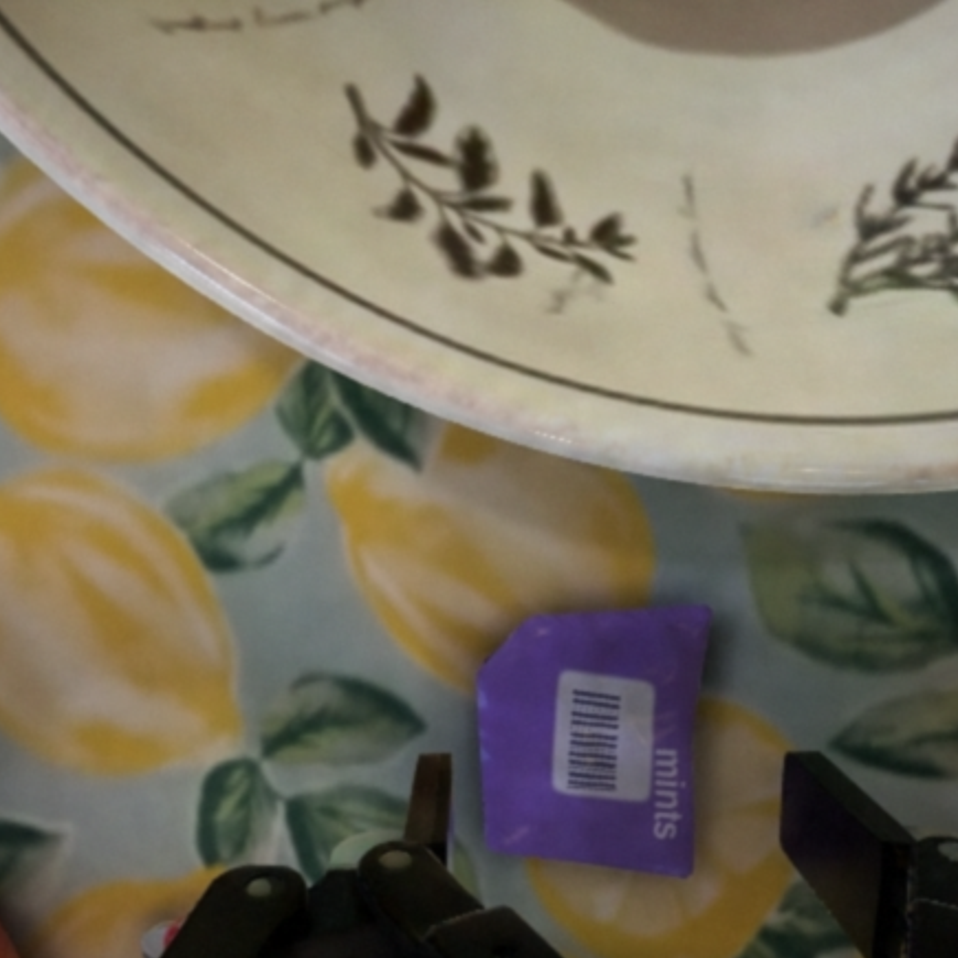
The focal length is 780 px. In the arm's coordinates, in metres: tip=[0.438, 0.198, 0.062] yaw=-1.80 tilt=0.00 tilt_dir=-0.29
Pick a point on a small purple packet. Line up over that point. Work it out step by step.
Small purple packet: at (606, 798)
Spot straight below the gripper: (595, 749)
Offset right in the picture ≈ 0.003 m
Offset up in the picture ≈ -0.013 m
Picture right, in the arm's axes = (cos(yaw), sin(yaw)) = (cos(-1.80), sin(-1.80)) = (-0.227, -0.974)
Picture up, in the arm's axes = (-sin(yaw), cos(yaw)) = (0.974, -0.227)
Move = offset right * picture right + offset up * picture up = 0.003 * (-0.227, -0.974) + (-0.013) * (0.974, -0.227) = (-0.013, 0.000) m
Goal = tip + move = (0.438, 0.198) + (-0.013, 0.000) = (0.425, 0.198) m
Length of the move = sqrt((-0.013)^2 + 0.000^2) = 0.013 m
Lined up to begin with (within 0.02 m)? 0.013 < 0.02, so yes
